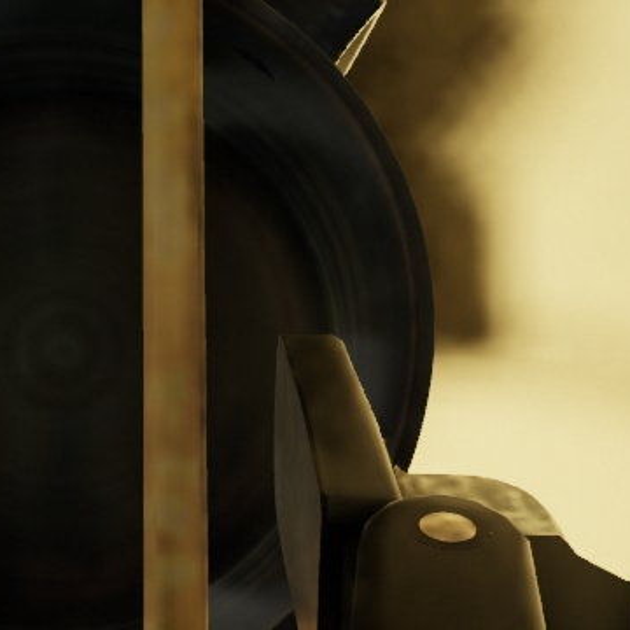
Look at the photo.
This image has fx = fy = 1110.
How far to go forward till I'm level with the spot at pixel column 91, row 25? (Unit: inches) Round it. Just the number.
3
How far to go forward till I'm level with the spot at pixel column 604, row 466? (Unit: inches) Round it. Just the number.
2
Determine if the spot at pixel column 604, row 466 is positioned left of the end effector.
Nope.
